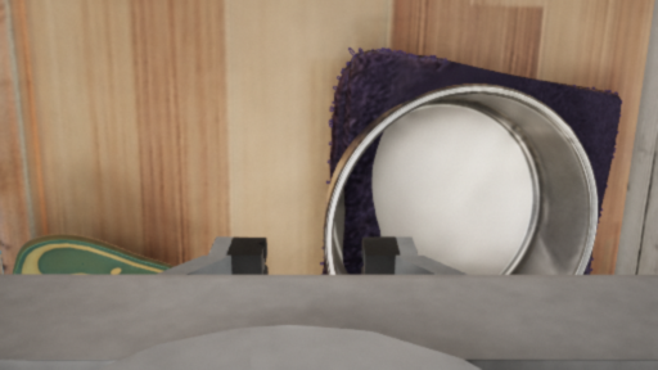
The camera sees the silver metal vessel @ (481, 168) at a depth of 25.5 cm.
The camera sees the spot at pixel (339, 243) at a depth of 24.9 cm.
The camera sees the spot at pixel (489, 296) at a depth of 13.8 cm.
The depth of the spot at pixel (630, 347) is 12.0 cm.
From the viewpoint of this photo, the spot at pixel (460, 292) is 14.0 cm away.
